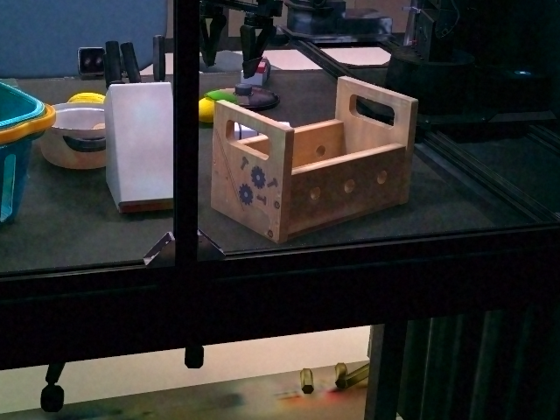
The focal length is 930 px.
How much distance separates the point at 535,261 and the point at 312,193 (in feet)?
0.838

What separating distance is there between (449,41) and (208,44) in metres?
0.346

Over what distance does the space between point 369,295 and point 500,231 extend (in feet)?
0.518

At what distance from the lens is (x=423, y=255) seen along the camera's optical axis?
3.237 feet

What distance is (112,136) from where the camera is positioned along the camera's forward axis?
104.9 cm

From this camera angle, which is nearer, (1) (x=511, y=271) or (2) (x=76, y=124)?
(1) (x=511, y=271)

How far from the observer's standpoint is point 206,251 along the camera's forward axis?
0.900 m

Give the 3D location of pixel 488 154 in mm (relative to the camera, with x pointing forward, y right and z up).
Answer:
(1306, 291, 78)

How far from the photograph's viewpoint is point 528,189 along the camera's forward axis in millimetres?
1188

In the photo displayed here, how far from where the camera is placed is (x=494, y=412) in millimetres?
1596

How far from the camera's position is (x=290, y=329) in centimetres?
99.8

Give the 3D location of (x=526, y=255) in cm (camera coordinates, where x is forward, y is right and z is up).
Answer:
(102.2, 26.9, -5.0)

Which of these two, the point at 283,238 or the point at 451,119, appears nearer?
the point at 283,238

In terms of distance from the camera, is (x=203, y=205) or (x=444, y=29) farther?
(x=444, y=29)

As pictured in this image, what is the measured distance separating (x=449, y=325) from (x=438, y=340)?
2.29 inches

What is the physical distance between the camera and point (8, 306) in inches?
33.68

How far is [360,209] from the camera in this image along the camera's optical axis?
1.070 meters
